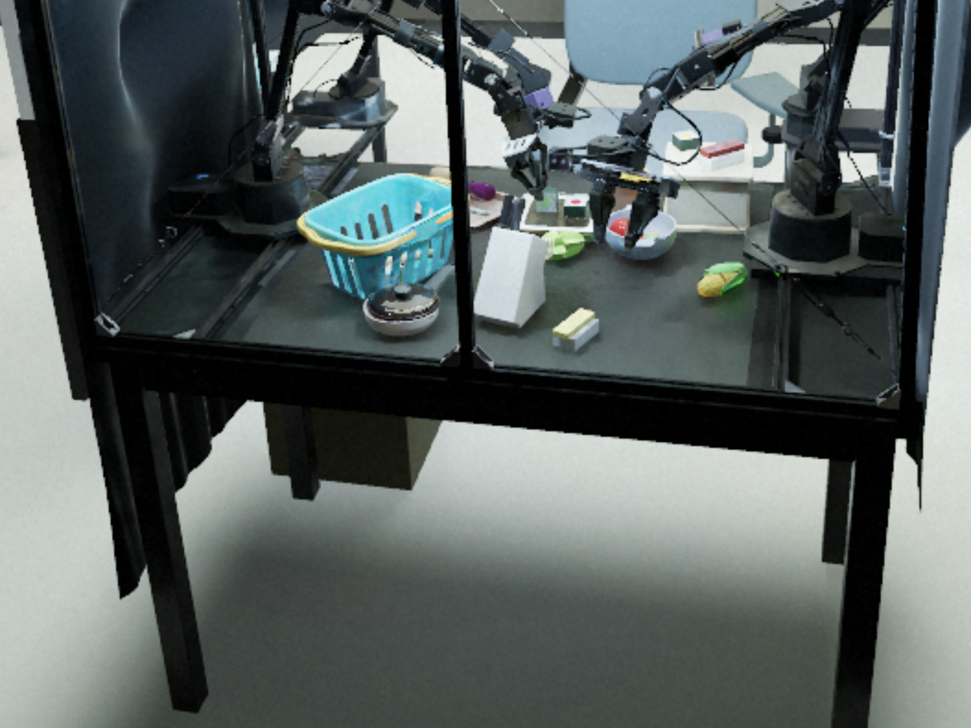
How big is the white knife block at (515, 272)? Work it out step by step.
Real span ~ 14.5 cm
Edges: (503, 326), (525, 234)
Span in pixels = sqrt((525 - 503)**2 + (326 - 234)**2) = 95 px
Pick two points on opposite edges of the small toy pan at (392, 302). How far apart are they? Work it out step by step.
Real span ~ 11.3 cm
Edges: (367, 302), (440, 302)
Span in pixels = 440 - 367 = 73 px
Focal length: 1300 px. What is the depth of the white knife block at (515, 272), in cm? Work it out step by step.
Distance = focal length * real span / span in pixels = 1300 * 14.5 / 95 = 198.4 cm
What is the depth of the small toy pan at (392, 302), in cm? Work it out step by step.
Distance = focal length * real span / span in pixels = 1300 * 11.3 / 73 = 201.2 cm
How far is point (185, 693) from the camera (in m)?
2.294
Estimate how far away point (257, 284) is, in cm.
216.8
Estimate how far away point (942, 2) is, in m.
1.630
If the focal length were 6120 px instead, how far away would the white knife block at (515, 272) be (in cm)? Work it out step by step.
Distance = focal length * real span / span in pixels = 6120 * 14.5 / 95 = 934.1 cm
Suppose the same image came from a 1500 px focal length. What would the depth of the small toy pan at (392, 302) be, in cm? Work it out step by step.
Distance = focal length * real span / span in pixels = 1500 * 11.3 / 73 = 232.2 cm
